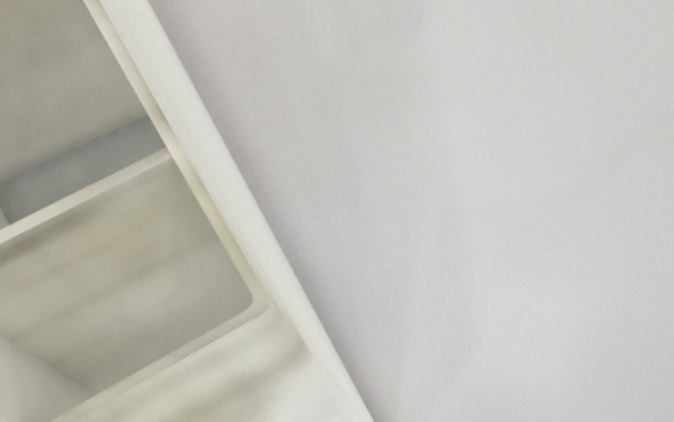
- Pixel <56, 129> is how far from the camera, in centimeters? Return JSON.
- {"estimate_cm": 29.5}
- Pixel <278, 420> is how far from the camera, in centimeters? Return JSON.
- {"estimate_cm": 27.1}
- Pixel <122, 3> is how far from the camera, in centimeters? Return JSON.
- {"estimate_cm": 25.4}
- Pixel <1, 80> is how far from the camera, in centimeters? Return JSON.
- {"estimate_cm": 26.4}
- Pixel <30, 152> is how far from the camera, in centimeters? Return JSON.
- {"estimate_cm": 30.1}
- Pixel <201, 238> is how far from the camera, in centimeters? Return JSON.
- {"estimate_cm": 26.3}
